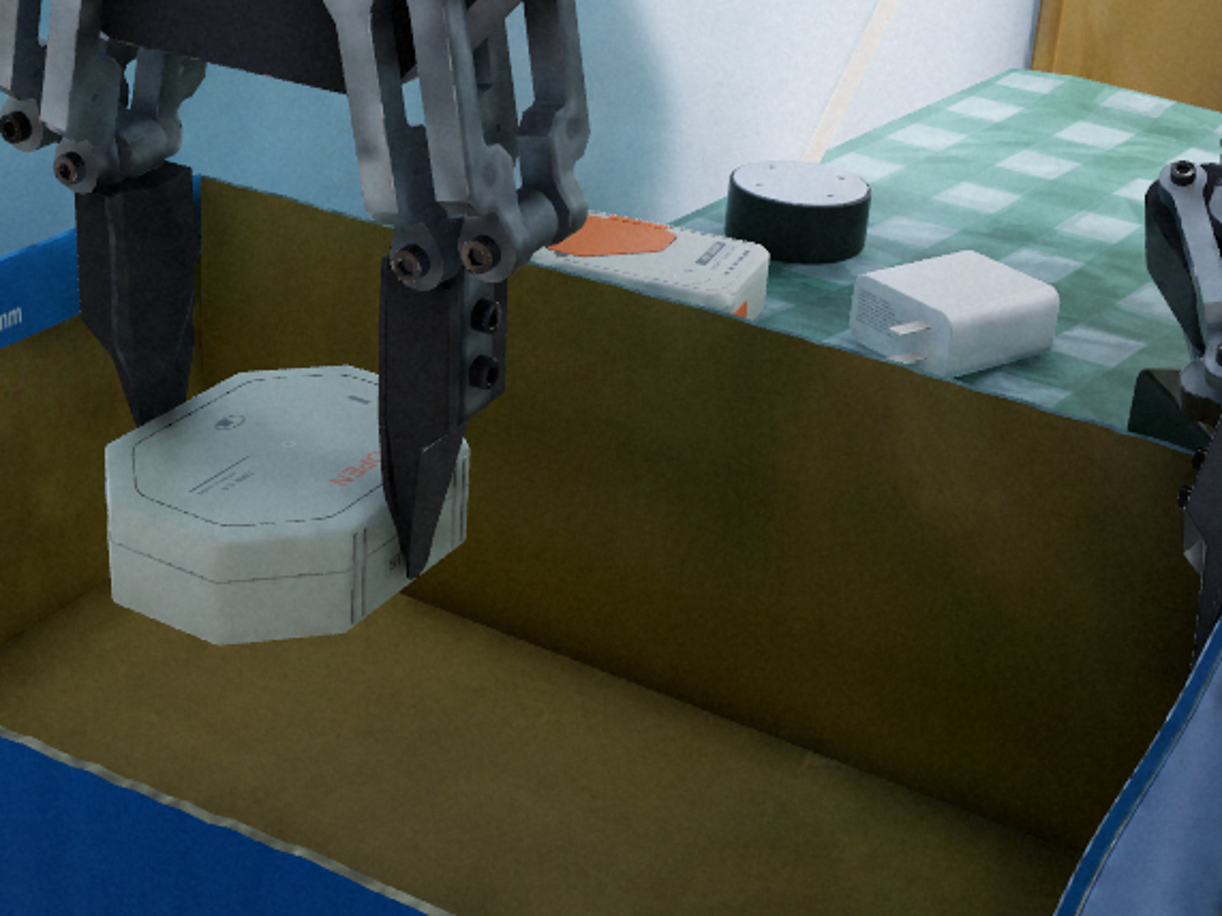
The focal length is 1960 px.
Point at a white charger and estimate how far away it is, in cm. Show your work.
Position in the image: (917, 315)
Edge pixels: (854, 338), (1056, 291)
Span in the image = √((1056 − 854)² + (338 − 291)²) = 207 px
Actual span ≈ 7.9 cm
Distance = focal length × actual span ÷ span in the image = 1960 × 7.9 ÷ 207 = 74.8 cm
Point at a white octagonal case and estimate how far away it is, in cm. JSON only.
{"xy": [302, 525], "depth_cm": 32.1}
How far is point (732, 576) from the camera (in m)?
0.517
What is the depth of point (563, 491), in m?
0.540
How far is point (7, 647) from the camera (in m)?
0.548
